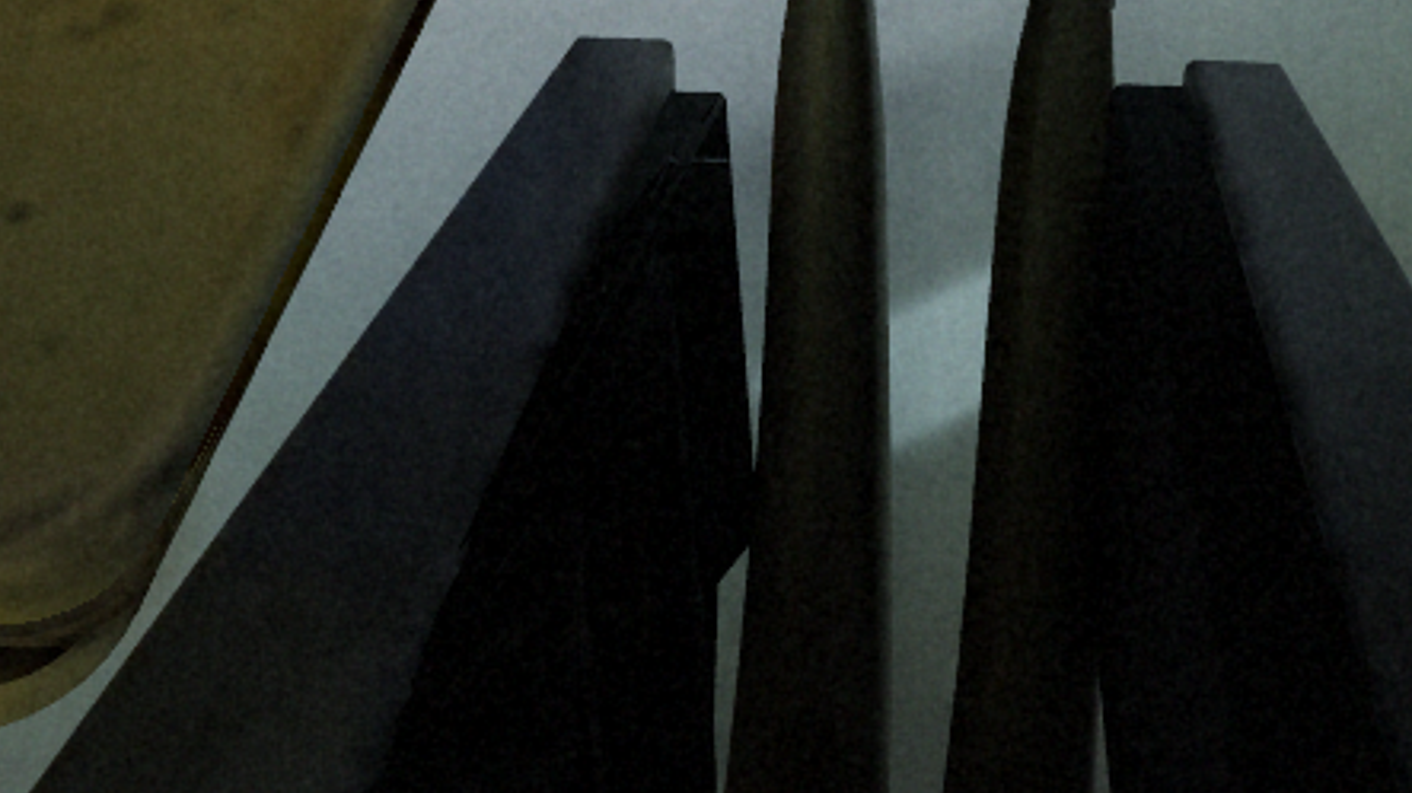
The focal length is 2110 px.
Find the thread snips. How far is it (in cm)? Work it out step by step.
Pixel: (1031, 711)
Endpoints: (761, 379), (1095, 409)
Apparent size = sqrt((1095 - 761)^2 + (409 - 379)^2) = 335 px
Actual size: about 1.3 cm
Depth = focal length * actual size / apparent size = 2110 * 1.3 / 335 = 8.2 cm
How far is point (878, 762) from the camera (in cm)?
8.0
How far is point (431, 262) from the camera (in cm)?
6.2
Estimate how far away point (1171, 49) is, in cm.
13.0
